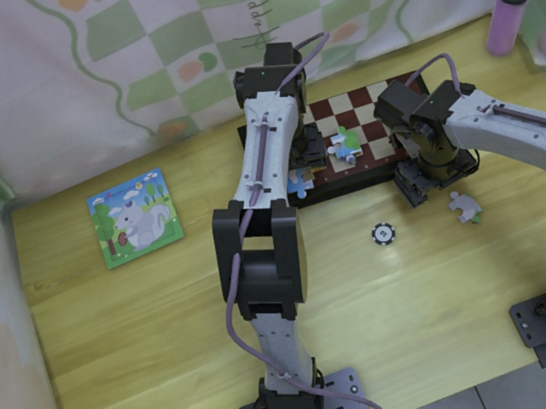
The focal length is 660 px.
What is the depth value of the round chip located at <386, 233>, in inches? Return JSON.
=> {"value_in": 44.4}
I want to know how far the spot at <329, 215> is from the camera. [inches] Return JSON.
=> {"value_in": 45.7}
What's the z-distance of the puzzle board located at <131, 209> from the camera, in inches? Return JSON.
=> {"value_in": 48.2}
Tell me the distance from the camera to the spot at <106, 312>. [inches] Return JSON.
=> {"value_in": 45.8}
In this picture, how far from the camera is the spot at <121, 395>, in inches? Return JSON.
=> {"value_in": 43.5}
How much distance separates the camera from the spot at <159, 190>, in inches? Return JSON.
=> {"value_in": 48.4}
